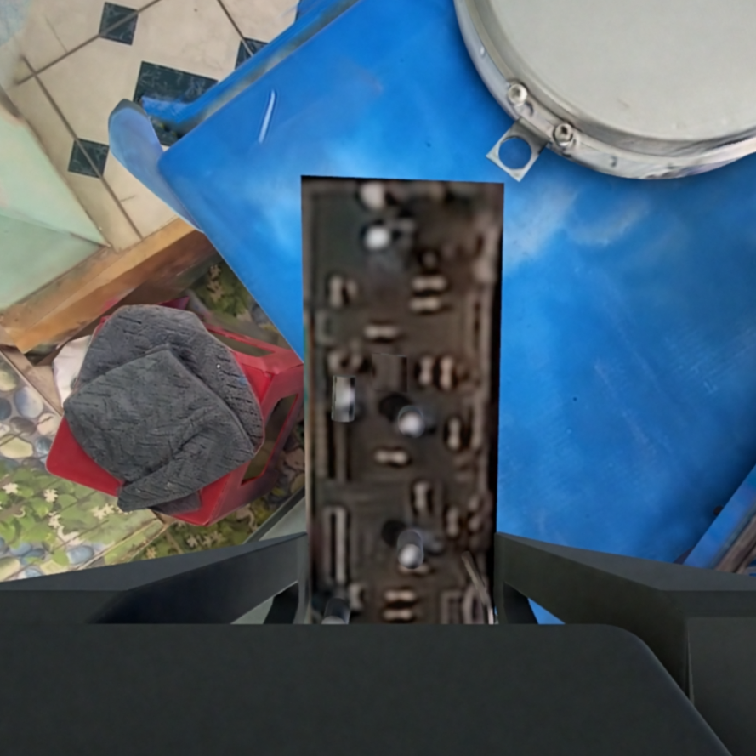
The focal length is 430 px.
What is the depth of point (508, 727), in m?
0.030
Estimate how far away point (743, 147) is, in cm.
18.5
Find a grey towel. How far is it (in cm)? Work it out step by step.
Position in the image: (148, 394)
Edge pixels: (107, 318), (210, 483)
Size in pixels = sqrt((210 - 107)**2 + (483 - 318)**2) = 195 px
Real size ~ 25.1 cm
Depth = focal length * real size / size in pixels = 430 * 25.1 / 195 = 55.3 cm
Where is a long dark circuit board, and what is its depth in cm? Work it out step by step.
Position in the image: (428, 324)
Edge pixels: (304, 399), (499, 399)
Size in pixels = 499 - 304 = 195 px
Real size ~ 4.9 cm
Depth = focal length * real size / size in pixels = 430 * 4.9 / 195 = 10.8 cm
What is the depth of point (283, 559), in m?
0.089
